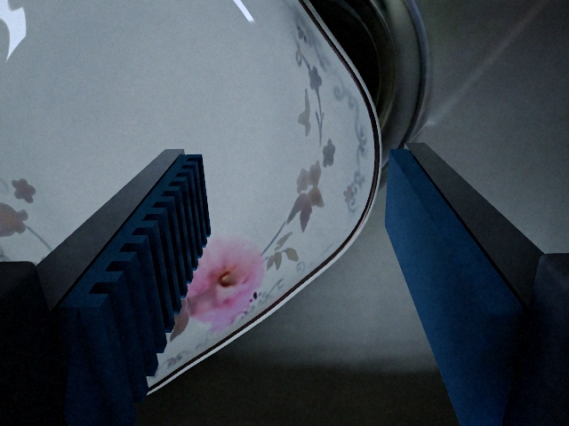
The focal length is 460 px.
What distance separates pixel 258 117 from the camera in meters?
0.180

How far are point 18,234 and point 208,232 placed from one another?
6.85 inches

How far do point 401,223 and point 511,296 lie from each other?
3.3 cm

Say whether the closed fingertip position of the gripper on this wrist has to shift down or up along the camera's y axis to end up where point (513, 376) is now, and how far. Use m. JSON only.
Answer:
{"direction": "down", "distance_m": 0.019}

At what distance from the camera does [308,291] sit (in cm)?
19.7

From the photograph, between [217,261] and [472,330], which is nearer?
[472,330]

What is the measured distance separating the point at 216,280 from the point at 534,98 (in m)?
0.139

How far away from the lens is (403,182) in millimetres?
71

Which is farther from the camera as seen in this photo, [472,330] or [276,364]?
[276,364]

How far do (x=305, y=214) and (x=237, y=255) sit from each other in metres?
0.041

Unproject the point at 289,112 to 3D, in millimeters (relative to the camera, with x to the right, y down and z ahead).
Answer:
(2, -38, 171)

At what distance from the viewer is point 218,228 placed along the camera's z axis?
0.193 metres

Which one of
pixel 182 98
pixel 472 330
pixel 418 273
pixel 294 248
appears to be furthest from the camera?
pixel 182 98

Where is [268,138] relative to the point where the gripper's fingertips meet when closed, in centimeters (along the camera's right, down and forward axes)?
(-0.8, -2.5, 9.3)

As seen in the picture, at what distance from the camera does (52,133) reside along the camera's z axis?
21.3 centimetres

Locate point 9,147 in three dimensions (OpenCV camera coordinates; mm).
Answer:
(-132, -31, 219)

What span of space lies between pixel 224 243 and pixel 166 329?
5.22 inches

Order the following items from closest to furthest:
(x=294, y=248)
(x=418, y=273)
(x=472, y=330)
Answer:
(x=472, y=330) → (x=418, y=273) → (x=294, y=248)

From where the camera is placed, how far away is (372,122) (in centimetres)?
13.6

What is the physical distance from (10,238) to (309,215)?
0.151 metres

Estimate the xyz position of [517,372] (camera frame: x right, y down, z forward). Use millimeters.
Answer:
(20, 14, 40)

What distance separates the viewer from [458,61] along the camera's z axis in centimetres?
16.4

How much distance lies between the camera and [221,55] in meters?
0.180

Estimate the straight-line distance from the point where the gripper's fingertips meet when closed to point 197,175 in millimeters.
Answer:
19

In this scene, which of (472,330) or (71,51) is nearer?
(472,330)

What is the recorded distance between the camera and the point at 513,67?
15.7 centimetres

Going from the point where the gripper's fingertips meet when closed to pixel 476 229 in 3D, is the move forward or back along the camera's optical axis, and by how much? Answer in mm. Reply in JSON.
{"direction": "back", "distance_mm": 36}
